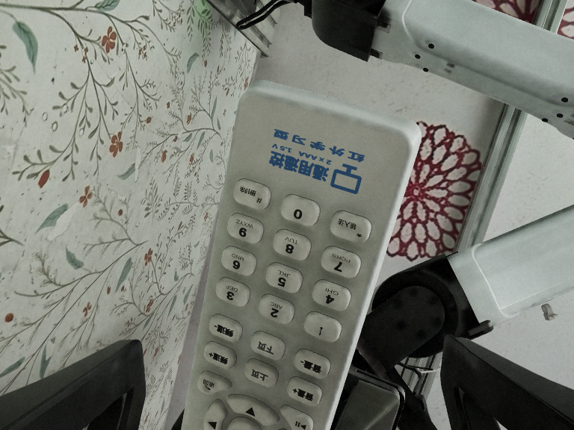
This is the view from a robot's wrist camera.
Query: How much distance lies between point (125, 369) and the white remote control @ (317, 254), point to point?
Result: About 5.7 cm.
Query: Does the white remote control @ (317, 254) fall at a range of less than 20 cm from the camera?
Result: Yes
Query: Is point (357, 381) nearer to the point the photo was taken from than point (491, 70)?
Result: Yes
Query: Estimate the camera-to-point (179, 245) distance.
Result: It's 59.2 cm away.
